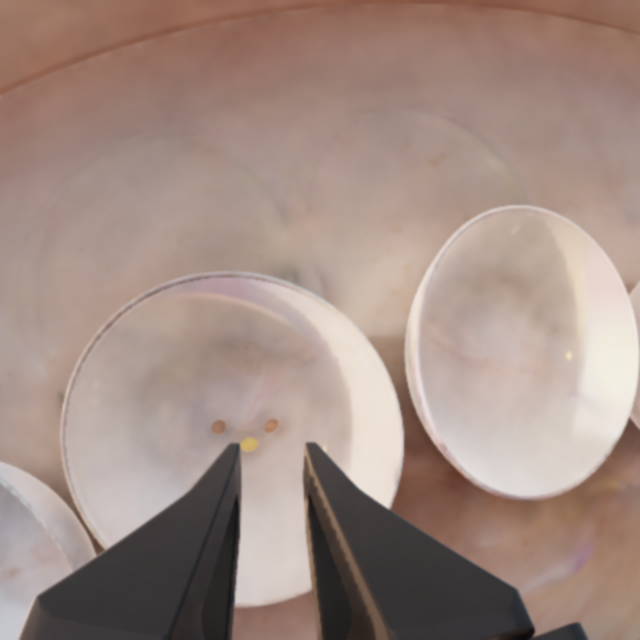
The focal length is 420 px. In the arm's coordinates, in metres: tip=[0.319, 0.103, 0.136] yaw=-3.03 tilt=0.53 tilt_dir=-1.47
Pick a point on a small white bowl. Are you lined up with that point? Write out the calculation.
Small white bowl: at (543, 390)
Where the gripper would land: (269, 430)
Error right in the picture ≈ 0.140 m
Error up in the picture ≈ 0.011 m
Picture right, in the arm's axes = (cos(yaw), sin(yaw)) = (cos(-3.03), sin(-3.03)) = (-0.994, -0.111)
Picture up, in the arm's axes = (-sin(yaw), cos(yaw)) = (0.111, -0.994)
Move = error right * picture right + error up * picture up = 0.140 * (-0.994, -0.111) + 0.011 * (0.111, -0.994) = (-0.138, -0.026) m
Target = tip + move = (0.319, 0.103) + (-0.138, -0.026) = (0.181, 0.077) m
Length of the move = sqrt((-0.138)^2 + (-0.026)^2) = 0.140 m
Lined up (within 0.02 m)? 0.140 >= 0.02, so no
